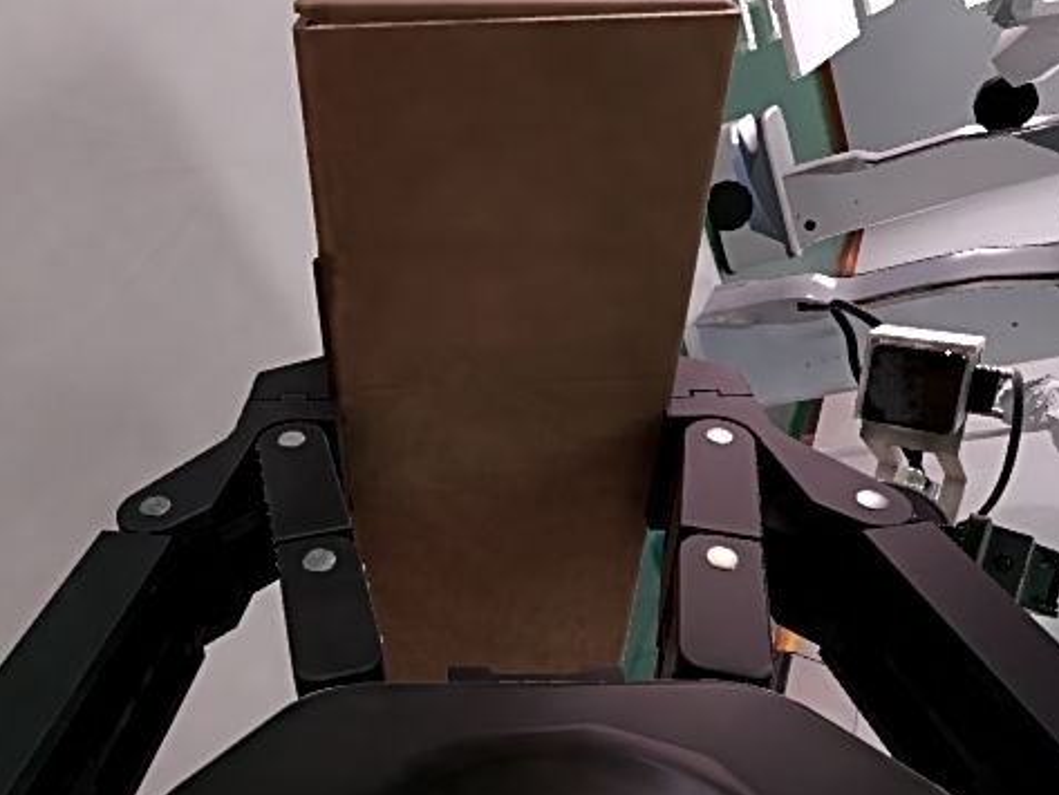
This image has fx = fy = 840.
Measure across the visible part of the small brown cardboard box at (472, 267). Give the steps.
Physical size ≈ 5.2 cm
Opposite edges: (313, 279), (698, 252)
Size in the image = √((698 − 313)² + (279 − 252)²) = 386 px
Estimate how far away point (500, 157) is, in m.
0.106
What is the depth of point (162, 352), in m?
0.376
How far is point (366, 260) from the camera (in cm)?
11.6
